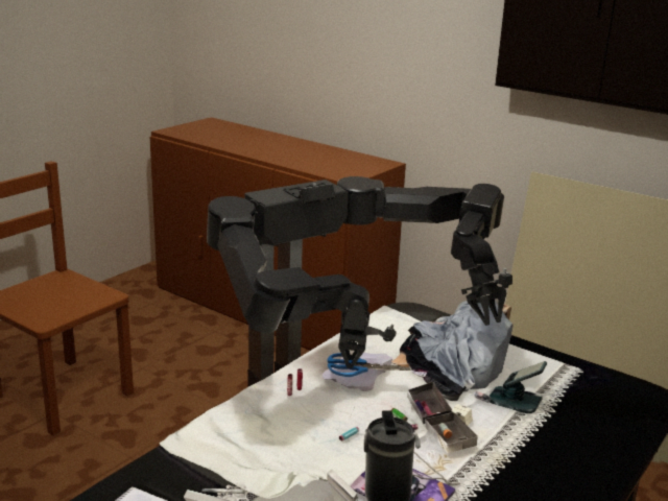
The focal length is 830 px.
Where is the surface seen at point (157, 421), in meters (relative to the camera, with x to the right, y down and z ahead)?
(-0.700, 0.675, 3.271)

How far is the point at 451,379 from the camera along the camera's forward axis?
2165 millimetres

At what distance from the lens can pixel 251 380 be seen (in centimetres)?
252.7

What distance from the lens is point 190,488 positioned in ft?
5.798

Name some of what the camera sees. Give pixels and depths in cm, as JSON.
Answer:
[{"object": "garment", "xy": [426, 371], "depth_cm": 220.9}, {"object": "dark green stand", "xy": [508, 394], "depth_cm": 209.3}, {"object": "chair", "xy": [47, 309], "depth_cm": 314.3}, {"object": "black tumbler", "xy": [395, 468], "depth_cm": 155.3}, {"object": "blue handled scissors", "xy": [359, 372], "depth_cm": 208.9}, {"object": "grey thread box", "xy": [462, 433], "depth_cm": 196.0}]

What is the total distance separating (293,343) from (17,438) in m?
1.324

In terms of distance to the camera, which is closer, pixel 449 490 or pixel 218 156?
pixel 449 490

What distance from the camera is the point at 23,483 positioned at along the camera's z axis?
114.00 inches

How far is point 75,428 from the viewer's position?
126.24 inches

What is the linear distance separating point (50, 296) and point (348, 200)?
60.24 inches

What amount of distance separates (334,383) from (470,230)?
53.3 centimetres

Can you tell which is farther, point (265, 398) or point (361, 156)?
point (361, 156)

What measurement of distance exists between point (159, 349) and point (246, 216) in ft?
6.221

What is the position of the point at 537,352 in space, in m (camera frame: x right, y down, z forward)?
(0.582, 0.292, 2.372)

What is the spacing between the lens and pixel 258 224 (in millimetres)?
2146

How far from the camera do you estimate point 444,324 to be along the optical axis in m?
2.325

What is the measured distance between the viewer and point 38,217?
3.303 metres

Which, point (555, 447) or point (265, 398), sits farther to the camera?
point (265, 398)
